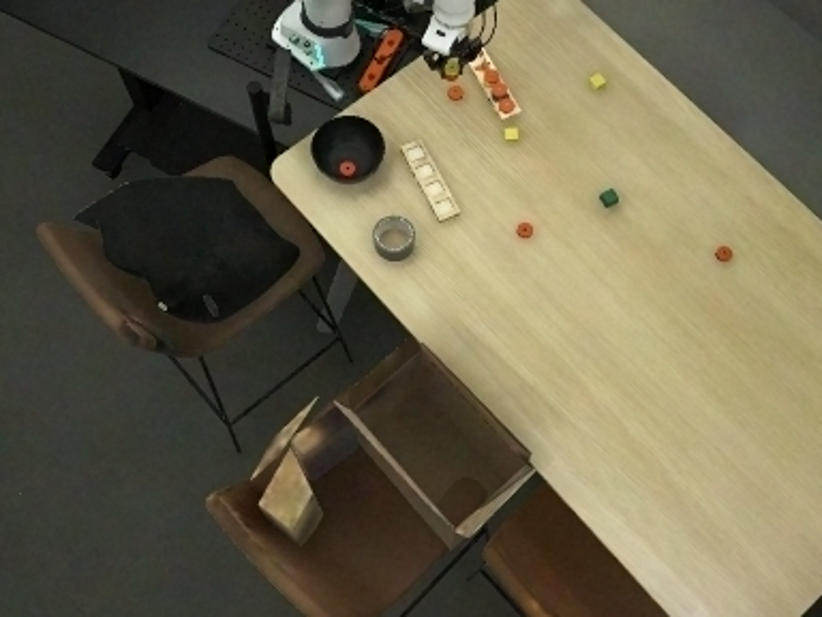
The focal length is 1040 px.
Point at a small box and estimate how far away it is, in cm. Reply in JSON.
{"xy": [296, 506], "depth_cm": 215.3}
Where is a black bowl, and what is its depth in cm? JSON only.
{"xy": [358, 146], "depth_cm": 245.6}
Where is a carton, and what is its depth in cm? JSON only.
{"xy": [416, 425], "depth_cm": 247.4}
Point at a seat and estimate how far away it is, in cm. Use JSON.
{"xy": [108, 292], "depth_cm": 237.4}
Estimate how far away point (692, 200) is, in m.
2.44
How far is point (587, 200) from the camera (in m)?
2.43
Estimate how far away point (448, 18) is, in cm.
217.8
